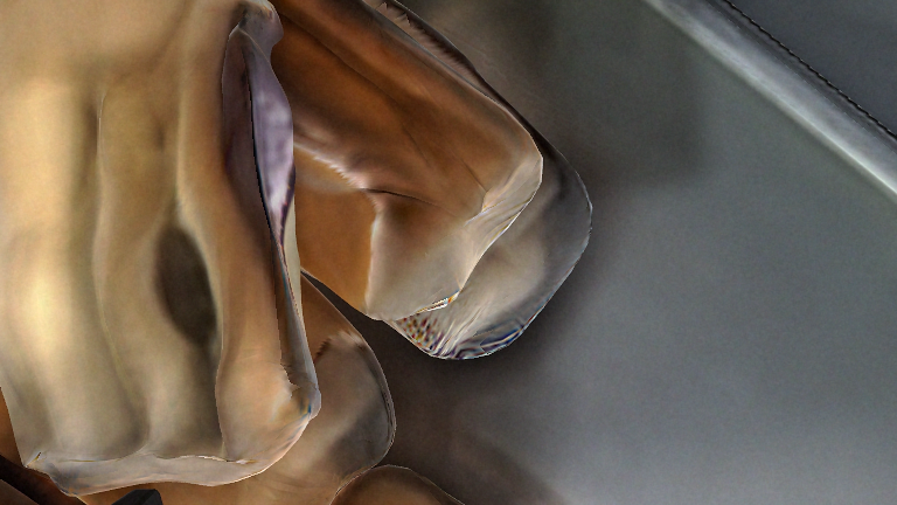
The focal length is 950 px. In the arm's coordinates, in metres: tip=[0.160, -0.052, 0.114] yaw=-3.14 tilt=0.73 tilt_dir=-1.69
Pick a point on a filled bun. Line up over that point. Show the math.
Filled bun: pixel (393, 133)
Where the gripper would land: (467, 493)
Offset right in the picture ≈ -0.019 m
Offset up in the picture ≈ 0.076 m
Picture right, in the arm's axes = (cos(yaw), sin(yaw)) = (cos(-3.14), sin(-3.14)) = (-1.000, -0.002)
Picture up, in the arm's axes = (-sin(yaw), cos(yaw)) = (0.002, -1.000)
Move = offset right × picture right + offset up × picture up = -0.019 × (-1.000, -0.002) + 0.076 × (0.002, -1.000) = (0.019, -0.076) m
Goal = tip + move = (0.160, -0.052) + (0.019, -0.076) = (0.179, -0.128) m
Length of the move = √(0.019² + (-0.076)²) = 0.078 m
Lined up before the move (within 0.02 m)? 0.078 ≥ 0.02, so no
